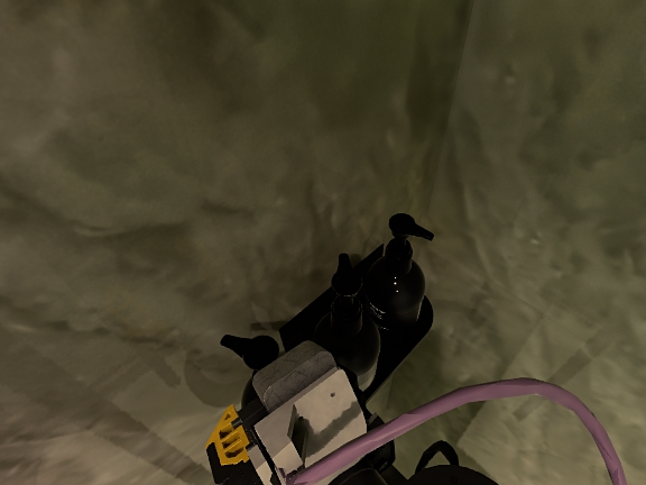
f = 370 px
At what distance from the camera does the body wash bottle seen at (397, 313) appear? ~15.6 inches
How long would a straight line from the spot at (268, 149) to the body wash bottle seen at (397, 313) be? ~9.3 inches
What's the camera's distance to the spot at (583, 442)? ~20.1 inches
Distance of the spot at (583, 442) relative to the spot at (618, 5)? ~22.2 inches
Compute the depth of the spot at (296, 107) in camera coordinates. ~9.3 inches
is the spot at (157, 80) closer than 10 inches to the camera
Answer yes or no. Yes
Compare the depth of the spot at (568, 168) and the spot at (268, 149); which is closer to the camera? The spot at (268, 149)
